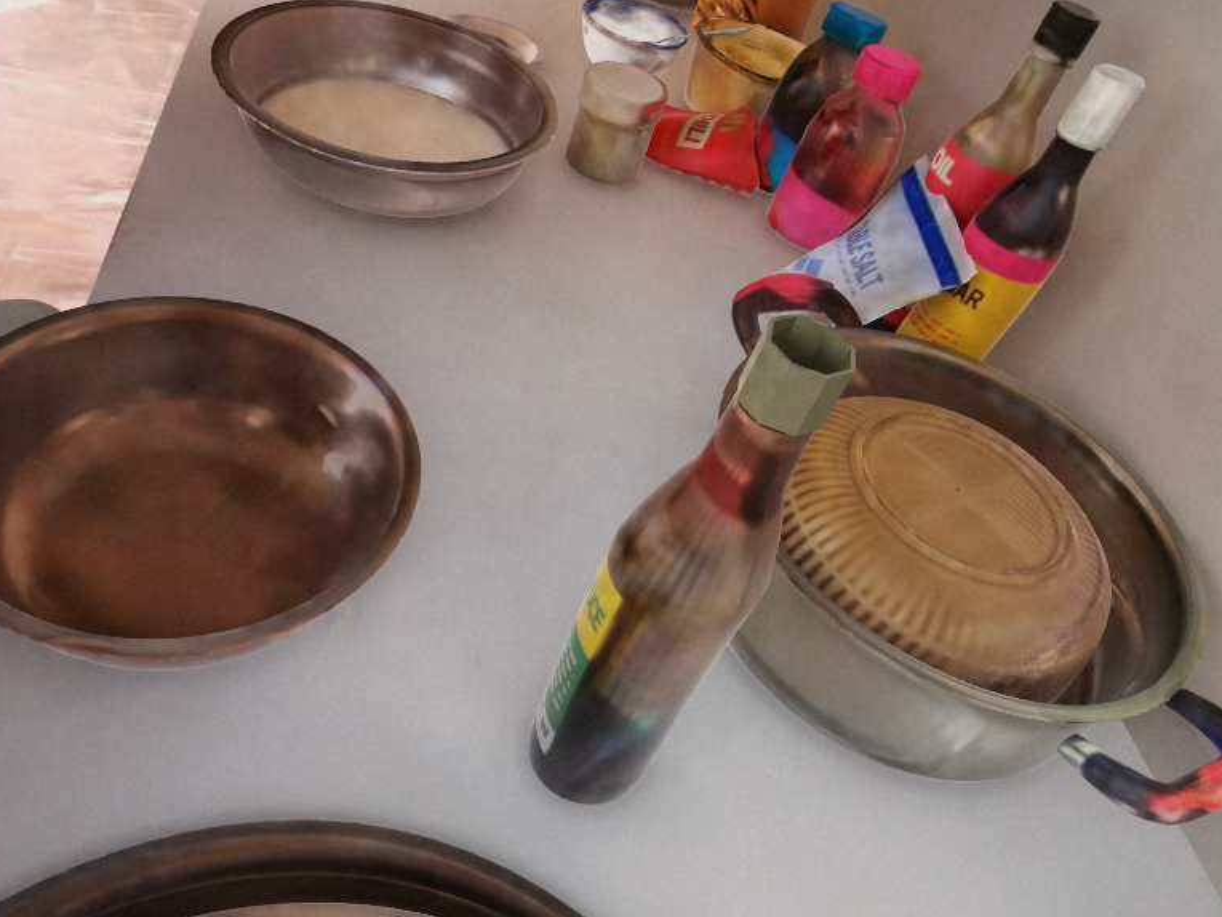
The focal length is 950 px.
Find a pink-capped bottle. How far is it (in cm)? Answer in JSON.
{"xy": [829, 180], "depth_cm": 75.0}
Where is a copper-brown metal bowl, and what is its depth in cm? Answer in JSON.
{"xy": [229, 437], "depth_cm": 49.0}
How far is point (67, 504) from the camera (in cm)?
44.4
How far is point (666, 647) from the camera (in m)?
0.320
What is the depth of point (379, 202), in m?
0.643
